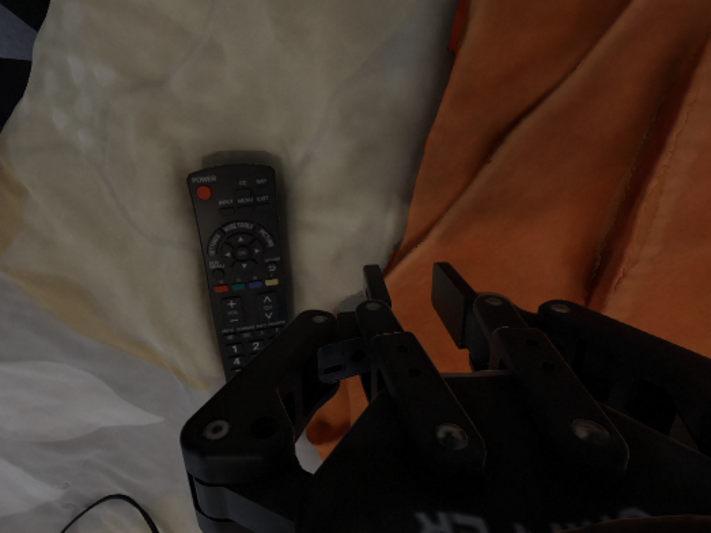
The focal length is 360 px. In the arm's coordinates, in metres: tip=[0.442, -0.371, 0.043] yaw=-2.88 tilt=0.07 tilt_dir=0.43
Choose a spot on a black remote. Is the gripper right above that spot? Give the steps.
Black remote: pixel (249, 287)
Going straight down, the gripper lands at: (390, 236)
Error right in the picture ~ -0.091 m
Error up in the picture ~ -0.027 m
Picture right, in the arm's axes = (cos(yaw), sin(yaw)) = (cos(-2.88), sin(-2.88)) = (-0.966, -0.259)
Picture up, in the arm's axes = (-sin(yaw), cos(yaw)) = (0.259, -0.966)
Move = error right * picture right + error up * picture up = -0.091 * (-0.966, -0.259) + (-0.027) * (0.259, -0.966) = (0.081, 0.050) m
Target = tip + move = (0.442, -0.371) + (0.081, 0.050) = (0.523, -0.321) m
Length of the move = sqrt(0.081**2 + 0.050**2) = 0.095 m
Lined up (within 0.02 m)? 0.095 >= 0.02, so no
